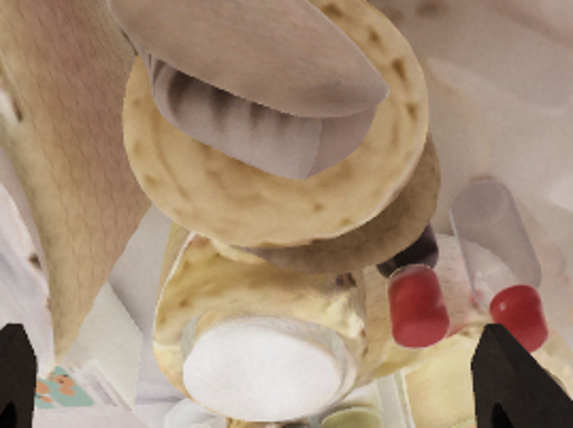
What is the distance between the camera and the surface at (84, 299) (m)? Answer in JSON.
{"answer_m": 0.21}

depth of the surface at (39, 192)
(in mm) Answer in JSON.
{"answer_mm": 167}

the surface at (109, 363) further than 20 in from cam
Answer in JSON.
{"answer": false}

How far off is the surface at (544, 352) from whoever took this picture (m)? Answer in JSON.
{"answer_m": 0.30}

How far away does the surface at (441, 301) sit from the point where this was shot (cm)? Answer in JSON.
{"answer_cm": 25}

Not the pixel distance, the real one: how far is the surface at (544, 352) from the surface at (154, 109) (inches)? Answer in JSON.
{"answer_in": 9}

